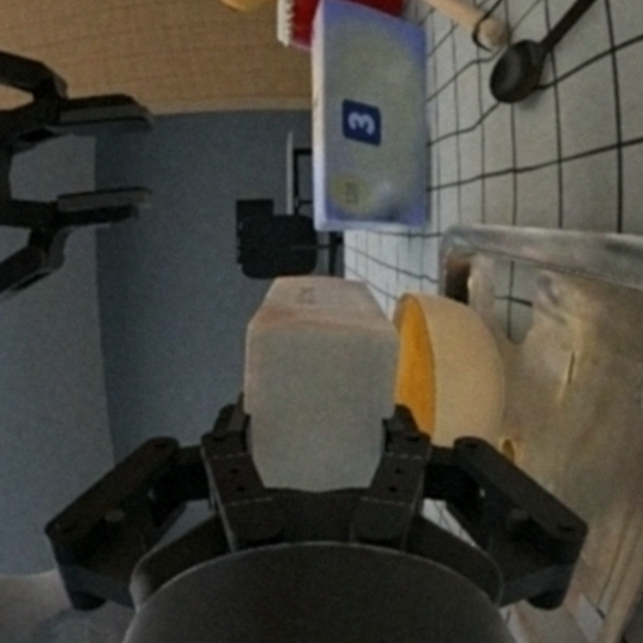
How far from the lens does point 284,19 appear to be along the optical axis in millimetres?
473

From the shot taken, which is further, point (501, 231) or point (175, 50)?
point (175, 50)

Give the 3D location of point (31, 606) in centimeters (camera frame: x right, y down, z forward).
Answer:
(-34.1, 33.6, 47.7)

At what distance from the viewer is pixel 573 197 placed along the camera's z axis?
0.207 metres

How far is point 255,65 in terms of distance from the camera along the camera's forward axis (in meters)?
1.118

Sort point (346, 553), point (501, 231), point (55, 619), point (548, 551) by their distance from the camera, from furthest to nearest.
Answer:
point (55, 619) → point (501, 231) → point (548, 551) → point (346, 553)

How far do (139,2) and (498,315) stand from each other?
44.94 inches

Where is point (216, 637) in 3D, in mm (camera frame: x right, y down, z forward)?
(-13, 40, 57)

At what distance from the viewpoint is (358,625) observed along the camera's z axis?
2.25 inches

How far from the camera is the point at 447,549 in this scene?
108 mm

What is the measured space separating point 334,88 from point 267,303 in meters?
0.265

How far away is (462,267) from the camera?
1.115 ft

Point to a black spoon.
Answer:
(517, 62)

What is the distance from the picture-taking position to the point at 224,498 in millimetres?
118

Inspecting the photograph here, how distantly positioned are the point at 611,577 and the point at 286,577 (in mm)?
175

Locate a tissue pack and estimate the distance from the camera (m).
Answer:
(389,53), 0.397 m

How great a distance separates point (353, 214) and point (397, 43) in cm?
15.6

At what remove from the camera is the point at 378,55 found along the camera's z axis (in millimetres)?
397

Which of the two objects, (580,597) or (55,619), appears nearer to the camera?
(580,597)
